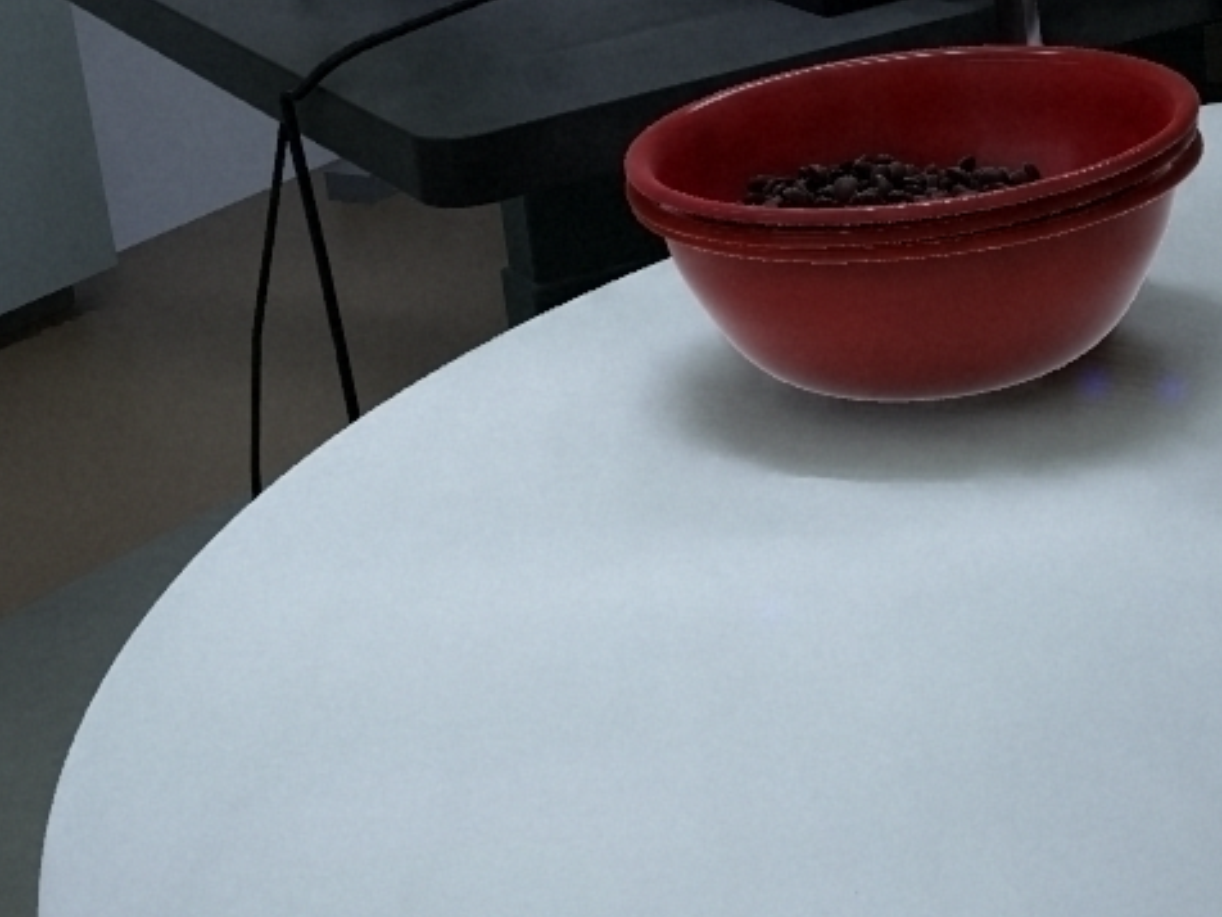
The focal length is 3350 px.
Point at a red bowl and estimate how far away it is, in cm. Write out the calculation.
Pixel: (1079, 139)
Opposite edges: (623, 169), (1198, 105)
Span in pixels = √((1198 - 623)² + (169 - 105)²) = 579 px
Actual span ≈ 16.2 cm
Distance from the camera = focal length · actual span / span in pixels = 3350 · 16.2 / 579 = 93.7 cm
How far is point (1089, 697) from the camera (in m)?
0.74
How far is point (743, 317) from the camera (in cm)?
92.2
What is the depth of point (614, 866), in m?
0.69
